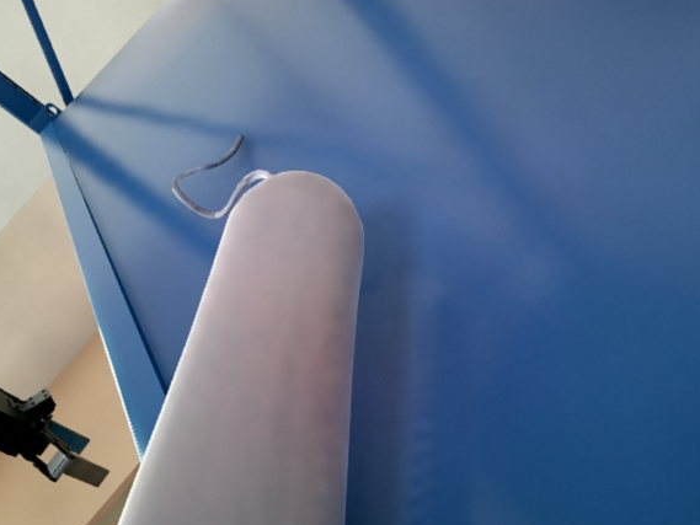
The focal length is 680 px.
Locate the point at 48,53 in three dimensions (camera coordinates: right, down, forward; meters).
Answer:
(-0.320, -0.222, 0.731)

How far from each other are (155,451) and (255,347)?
32 millimetres

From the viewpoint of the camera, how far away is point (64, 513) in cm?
140.5

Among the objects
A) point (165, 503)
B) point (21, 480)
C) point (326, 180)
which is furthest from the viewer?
point (21, 480)

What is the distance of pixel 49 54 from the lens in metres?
0.73

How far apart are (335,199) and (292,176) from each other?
0.02 m

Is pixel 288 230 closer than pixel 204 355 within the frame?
No

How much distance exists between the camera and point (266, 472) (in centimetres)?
14.8

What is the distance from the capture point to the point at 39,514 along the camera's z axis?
4.803 feet

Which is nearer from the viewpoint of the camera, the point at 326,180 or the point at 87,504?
the point at 326,180

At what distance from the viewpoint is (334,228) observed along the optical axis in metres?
0.20

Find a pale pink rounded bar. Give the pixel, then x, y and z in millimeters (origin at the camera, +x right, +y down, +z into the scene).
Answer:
(257,390), at (-21, 29, 160)

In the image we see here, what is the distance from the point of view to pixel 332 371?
0.569 feet

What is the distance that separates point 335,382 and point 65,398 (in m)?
1.70

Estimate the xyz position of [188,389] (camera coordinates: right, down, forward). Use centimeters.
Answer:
(-3.8, 3.0, 16.4)

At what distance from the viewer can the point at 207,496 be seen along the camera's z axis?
144 mm

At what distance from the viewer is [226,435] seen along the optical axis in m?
0.15
